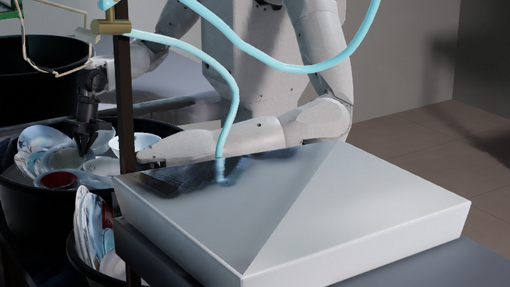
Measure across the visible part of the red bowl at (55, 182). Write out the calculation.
True span ≈ 9.4 cm
Edge pixels: (39, 182), (75, 176)
Span in the image = √((75 - 39)² + (182 - 176)²) = 36 px
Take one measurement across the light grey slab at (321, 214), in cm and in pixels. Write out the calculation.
True span ≈ 47.8 cm
Edge pixels: (152, 242), (453, 193)
Span in the image = √((453 - 152)² + (242 - 193)²) = 305 px
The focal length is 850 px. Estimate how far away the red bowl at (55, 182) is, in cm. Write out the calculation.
Depth = focal length × true span / span in the image = 850 × 9.4 / 36 = 221.9 cm
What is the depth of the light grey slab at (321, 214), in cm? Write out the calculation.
Depth = focal length × true span / span in the image = 850 × 47.8 / 305 = 133.2 cm
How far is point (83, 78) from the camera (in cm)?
234.5
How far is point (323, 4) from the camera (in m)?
2.074
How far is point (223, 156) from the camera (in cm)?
186.9
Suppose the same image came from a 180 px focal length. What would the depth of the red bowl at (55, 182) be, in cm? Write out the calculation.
Depth = focal length × true span / span in the image = 180 × 9.4 / 36 = 47.0 cm
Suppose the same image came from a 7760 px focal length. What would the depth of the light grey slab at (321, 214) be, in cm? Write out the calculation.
Depth = focal length × true span / span in the image = 7760 × 47.8 / 305 = 1216.2 cm
